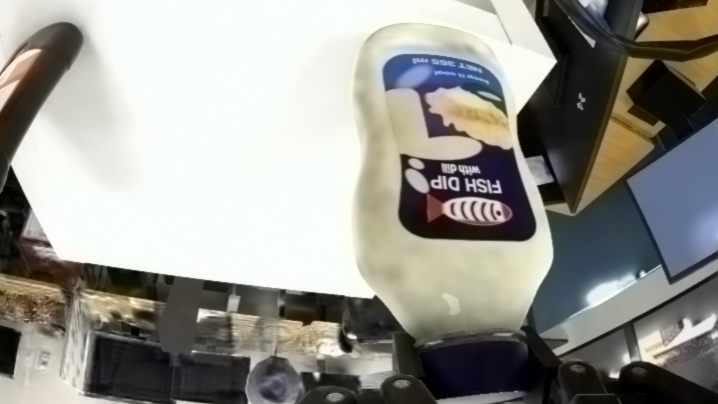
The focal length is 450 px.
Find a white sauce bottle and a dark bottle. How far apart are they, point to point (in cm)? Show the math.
White sauce bottle: pixel (429, 177), depth ≈ 16.0 cm
Dark bottle: pixel (35, 67), depth ≈ 18.9 cm
Difference in the image plane ≈ 21.6 cm
Depth difference = 18.9 - 16.0 = 2.9 cm
Straight-line distance = √(difference in the image plane² + depth difference²) = √(21.6² + 2.9²) = 21.8 cm
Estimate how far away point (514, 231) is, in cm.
15.4
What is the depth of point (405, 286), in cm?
14.6
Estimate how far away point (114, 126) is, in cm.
29.9
